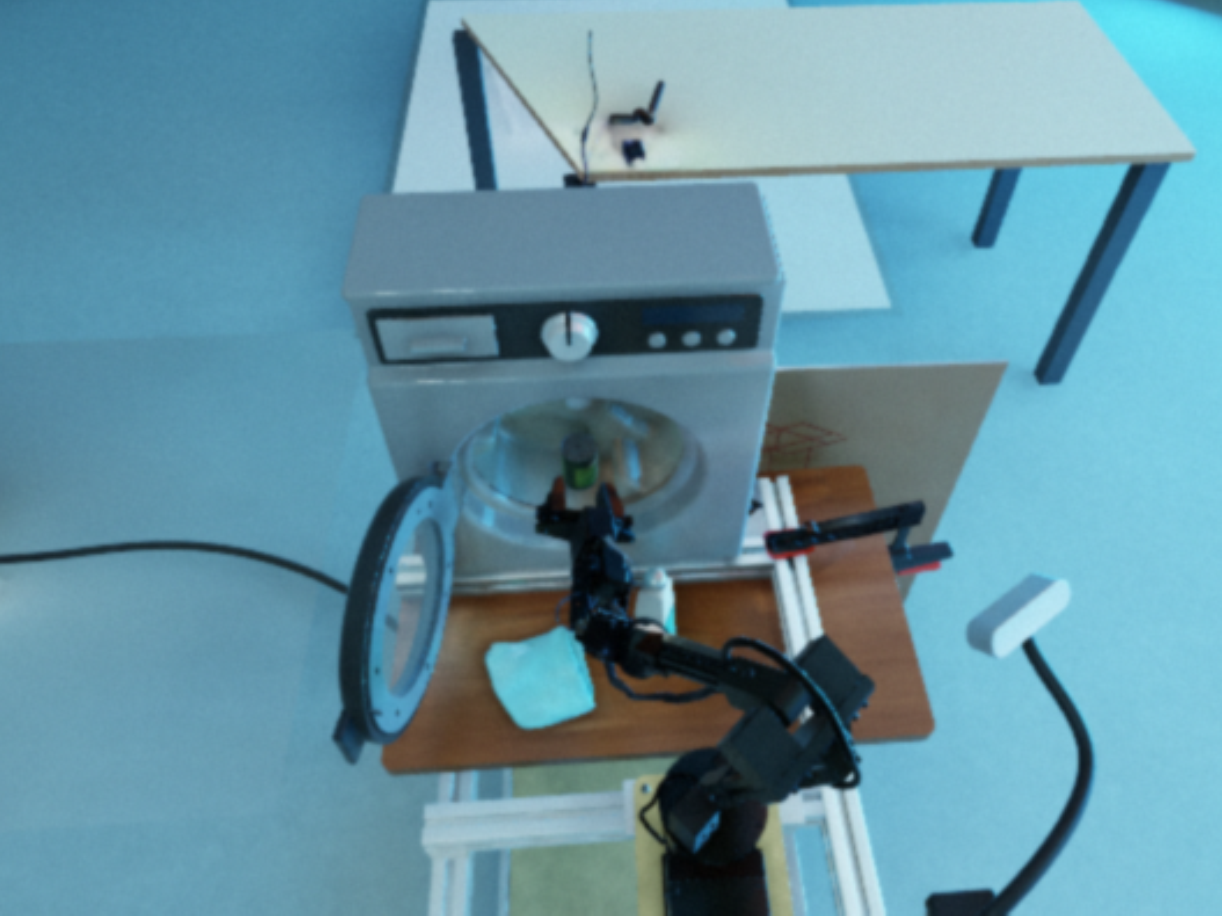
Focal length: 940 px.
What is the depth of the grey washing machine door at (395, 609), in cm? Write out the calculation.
True span: about 23.5 cm
Endpoints: (369, 741), (422, 475)
Span in pixels = sqrt((422 - 369)^2 + (741 - 475)^2) = 271 px
Depth = focal length * true span / span in pixels = 940 * 23.5 / 271 = 81.5 cm
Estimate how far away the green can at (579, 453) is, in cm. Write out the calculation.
True span: about 7.3 cm
Endpoints: (579, 431), (579, 491)
Span in pixels = 491 - 431 = 60 px
Depth = focal length * true span / span in pixels = 940 * 7.3 / 60 = 114.4 cm
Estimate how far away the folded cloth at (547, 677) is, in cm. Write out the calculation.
True span: about 10.4 cm
Endpoints: (496, 691), (586, 667)
Span in pixels = sqrt((586 - 496)^2 + (691 - 667)^2) = 93 px
Depth = focal length * true span / span in pixels = 940 * 10.4 / 93 = 105.1 cm
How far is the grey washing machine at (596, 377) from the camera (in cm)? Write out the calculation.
True span: about 37.8 cm
Endpoints: (368, 385), (774, 372)
Span in pixels = sqrt((774 - 368)^2 + (385 - 372)^2) = 406 px
Depth = focal length * true span / span in pixels = 940 * 37.8 / 406 = 87.5 cm
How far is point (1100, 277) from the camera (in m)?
2.11
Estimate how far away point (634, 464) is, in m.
1.12
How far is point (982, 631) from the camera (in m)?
0.69
